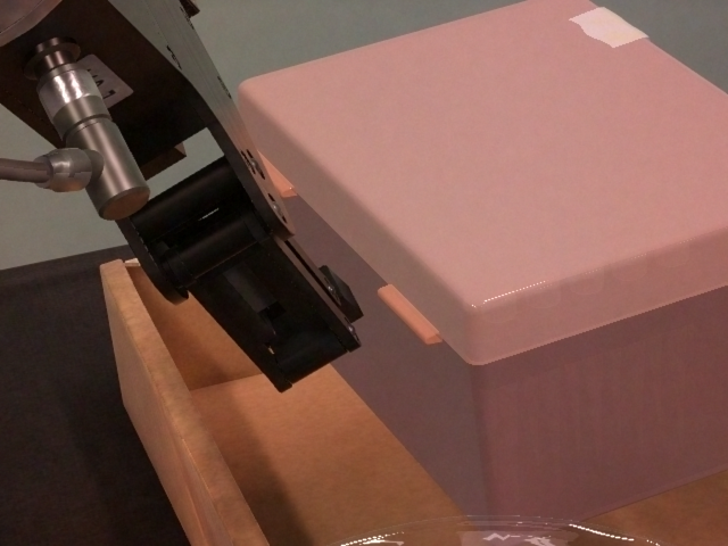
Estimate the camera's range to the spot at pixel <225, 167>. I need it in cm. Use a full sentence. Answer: From the lens, the spot at pixel <225, 167> is about 44.6cm away.
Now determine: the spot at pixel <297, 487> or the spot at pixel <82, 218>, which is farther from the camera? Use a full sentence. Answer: Given the spot at pixel <297, 487> and the spot at pixel <82, 218>, the farther one from the lens is the spot at pixel <82, 218>.
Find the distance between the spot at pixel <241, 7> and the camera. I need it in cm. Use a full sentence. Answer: The range from the camera to the spot at pixel <241, 7> is 101.5cm.
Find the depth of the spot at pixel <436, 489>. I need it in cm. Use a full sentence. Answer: The camera is separated from the spot at pixel <436, 489> by 61.1cm.
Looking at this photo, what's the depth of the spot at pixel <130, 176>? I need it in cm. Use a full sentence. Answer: Measured from the camera, the spot at pixel <130, 176> is 39.3cm away.
